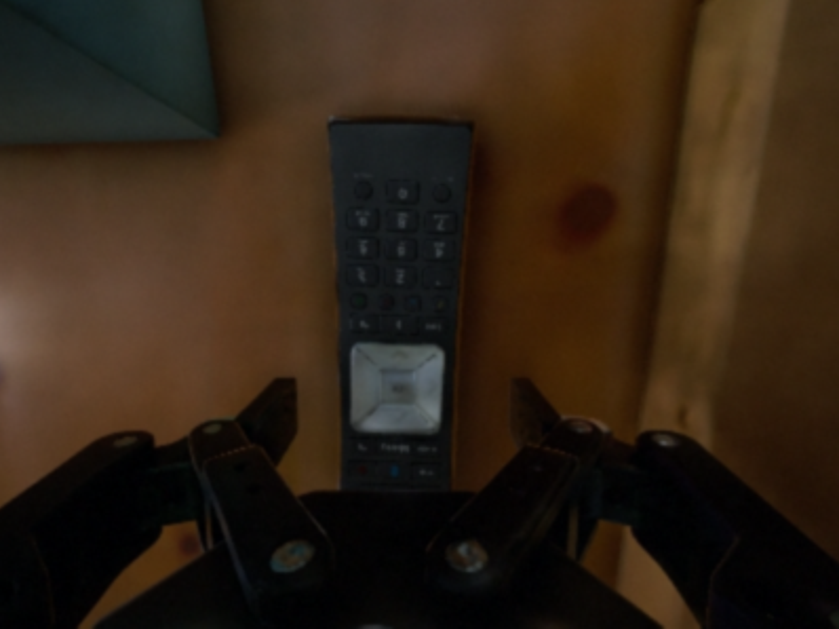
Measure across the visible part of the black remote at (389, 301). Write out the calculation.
Real span ≈ 4.5 cm
Endpoints: (335, 301), (461, 301)
Apparent span = 461 - 335 = 126 px
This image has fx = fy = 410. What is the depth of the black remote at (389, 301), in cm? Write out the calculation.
Distance from the camera = focal length × real span / apparent span = 410 × 4.5 / 126 = 14.6 cm
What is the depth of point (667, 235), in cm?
16.3
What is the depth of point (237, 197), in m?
0.165
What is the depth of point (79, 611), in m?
0.079
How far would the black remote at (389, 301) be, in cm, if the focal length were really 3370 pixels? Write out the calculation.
Distance from the camera = focal length × real span / apparent span = 3370 × 4.5 / 126 = 120.4 cm
